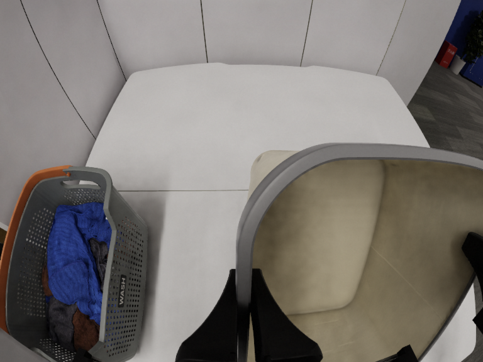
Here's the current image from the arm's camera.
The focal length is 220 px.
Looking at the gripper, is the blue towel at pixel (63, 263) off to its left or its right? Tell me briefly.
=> Going by the photo, left.
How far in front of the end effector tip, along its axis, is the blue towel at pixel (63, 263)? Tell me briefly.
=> Looks like 13.4 centimetres.
